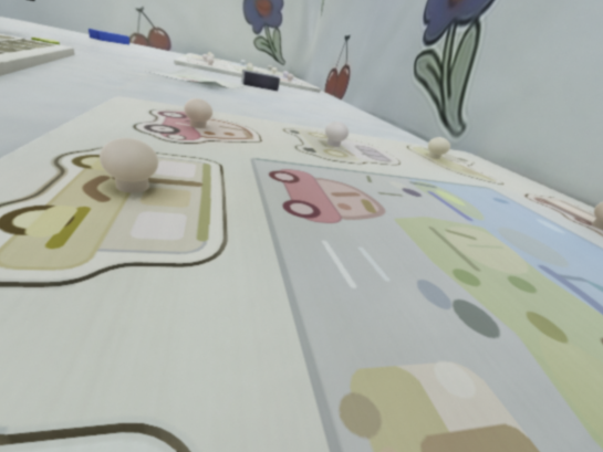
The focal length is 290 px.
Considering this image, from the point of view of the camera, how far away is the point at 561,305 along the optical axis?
0.204ft

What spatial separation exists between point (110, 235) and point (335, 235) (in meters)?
0.04

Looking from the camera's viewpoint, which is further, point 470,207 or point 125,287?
point 470,207

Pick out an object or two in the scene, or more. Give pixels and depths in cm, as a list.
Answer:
- animal peg puzzle board (205, 67): 42.9 cm

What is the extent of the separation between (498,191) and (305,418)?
13.9cm

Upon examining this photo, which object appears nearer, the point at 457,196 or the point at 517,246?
the point at 517,246

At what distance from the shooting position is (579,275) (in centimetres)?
7.6

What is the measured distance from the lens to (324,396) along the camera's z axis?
33mm

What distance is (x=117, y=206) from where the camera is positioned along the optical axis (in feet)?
0.19

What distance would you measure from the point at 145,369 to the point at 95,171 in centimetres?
5.8

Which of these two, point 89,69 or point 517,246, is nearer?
point 517,246

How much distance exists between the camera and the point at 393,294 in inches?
2.09

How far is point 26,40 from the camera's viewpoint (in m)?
0.27

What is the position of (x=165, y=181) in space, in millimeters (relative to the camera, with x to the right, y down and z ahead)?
(-35, -11, 73)

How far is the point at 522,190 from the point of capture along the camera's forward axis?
14.6 centimetres

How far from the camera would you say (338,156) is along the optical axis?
130mm

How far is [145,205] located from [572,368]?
8.1 centimetres

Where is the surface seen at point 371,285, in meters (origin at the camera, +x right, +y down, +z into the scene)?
(0.013, 0.011, 0.054)
